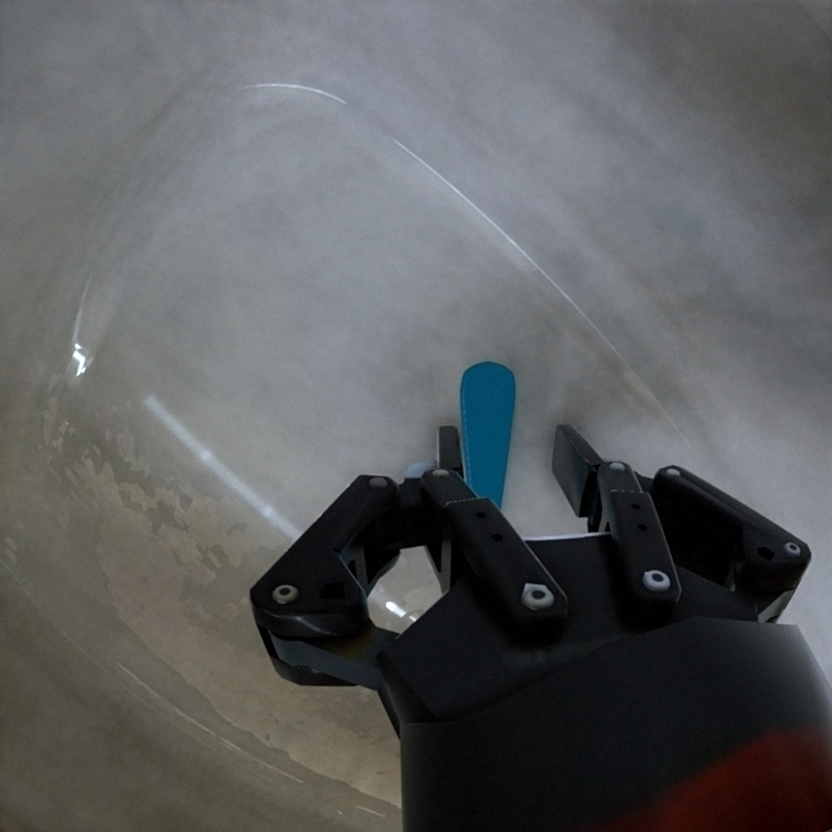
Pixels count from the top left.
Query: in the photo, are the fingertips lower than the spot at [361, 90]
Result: yes
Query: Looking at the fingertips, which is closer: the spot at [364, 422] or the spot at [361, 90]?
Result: the spot at [364, 422]
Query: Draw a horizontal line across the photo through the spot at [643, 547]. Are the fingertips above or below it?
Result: above
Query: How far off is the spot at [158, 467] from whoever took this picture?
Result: approximately 0.187 meters
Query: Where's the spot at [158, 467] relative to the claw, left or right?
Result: left
